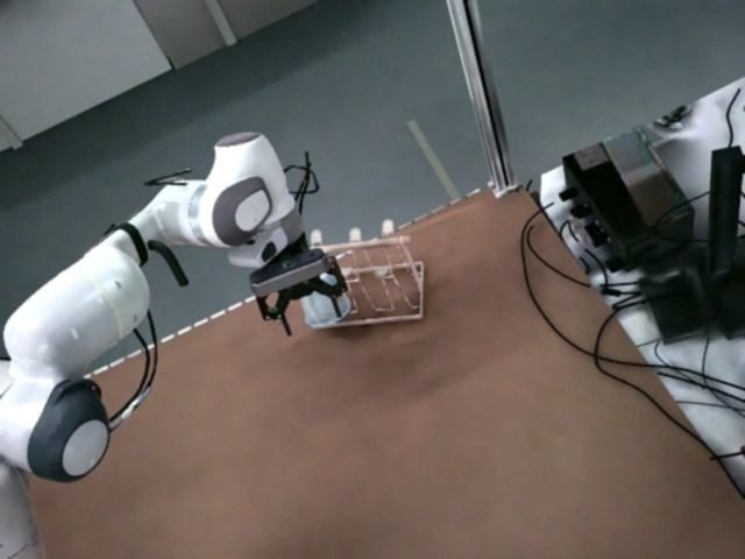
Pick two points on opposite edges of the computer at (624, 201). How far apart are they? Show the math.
Real size ~ 25.9 cm
Opposite edges: (594, 144), (654, 258)
Size in the image = sqrt((654 - 594)**2 + (258 - 144)**2) = 129 px
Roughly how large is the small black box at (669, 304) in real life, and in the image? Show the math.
Real size ~ 13.3 cm
Opposite edges: (660, 274), (682, 341)
Size in the image = sqrt((682 - 660)**2 + (341 - 274)**2) = 71 px
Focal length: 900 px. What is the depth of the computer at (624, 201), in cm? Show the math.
Depth = focal length * real size / size in the image = 900 * 25.9 / 129 = 180.7 cm
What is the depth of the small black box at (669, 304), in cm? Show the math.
Depth = focal length * real size / size in the image = 900 * 13.3 / 71 = 168.6 cm
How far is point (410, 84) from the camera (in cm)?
319.9
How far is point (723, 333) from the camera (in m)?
1.552
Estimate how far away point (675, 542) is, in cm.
137.7
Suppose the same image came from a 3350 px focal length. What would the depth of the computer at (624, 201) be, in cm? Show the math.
Depth = focal length * real size / size in the image = 3350 * 25.9 / 129 = 672.6 cm
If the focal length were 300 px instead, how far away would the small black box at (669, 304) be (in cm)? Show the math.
Depth = focal length * real size / size in the image = 300 * 13.3 / 71 = 56.2 cm
